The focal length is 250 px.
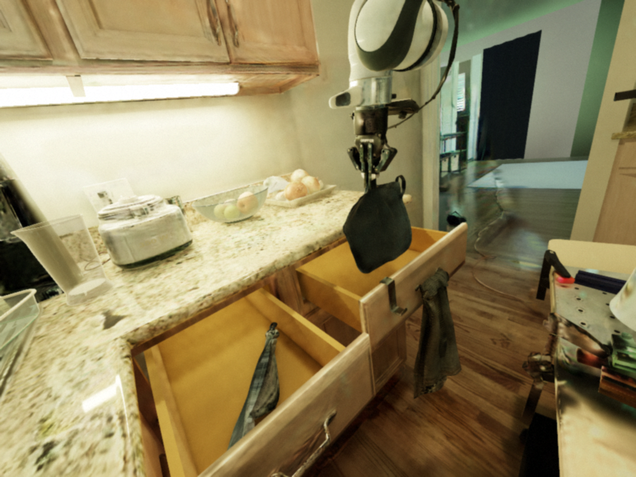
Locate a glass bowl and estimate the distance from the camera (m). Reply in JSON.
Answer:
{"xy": [231, 215], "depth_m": 0.877}

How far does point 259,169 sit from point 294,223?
0.514 m

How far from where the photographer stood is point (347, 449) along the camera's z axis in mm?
993

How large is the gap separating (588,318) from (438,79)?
203.5cm

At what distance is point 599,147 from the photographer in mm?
1401

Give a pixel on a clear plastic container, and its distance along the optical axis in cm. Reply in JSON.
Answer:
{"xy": [82, 282], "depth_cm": 55.3}

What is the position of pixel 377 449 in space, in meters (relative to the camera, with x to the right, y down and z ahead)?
(0.235, 0.830, 0.973)

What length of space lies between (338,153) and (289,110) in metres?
0.397

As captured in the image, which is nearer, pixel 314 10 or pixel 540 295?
pixel 540 295

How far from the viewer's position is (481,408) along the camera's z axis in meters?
1.043

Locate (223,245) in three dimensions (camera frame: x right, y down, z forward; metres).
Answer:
(-0.289, 0.020, 0.756)

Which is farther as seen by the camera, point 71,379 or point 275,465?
point 71,379

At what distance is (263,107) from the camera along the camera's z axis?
1164 mm

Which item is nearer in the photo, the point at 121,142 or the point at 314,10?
the point at 121,142

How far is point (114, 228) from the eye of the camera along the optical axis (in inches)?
24.85

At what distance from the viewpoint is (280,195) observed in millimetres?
1069

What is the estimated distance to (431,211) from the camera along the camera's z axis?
223.5 cm

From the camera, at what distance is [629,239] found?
4.747ft

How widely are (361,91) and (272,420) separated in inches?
22.17

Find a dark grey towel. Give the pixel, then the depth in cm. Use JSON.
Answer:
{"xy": [431, 350], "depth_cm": 62.1}
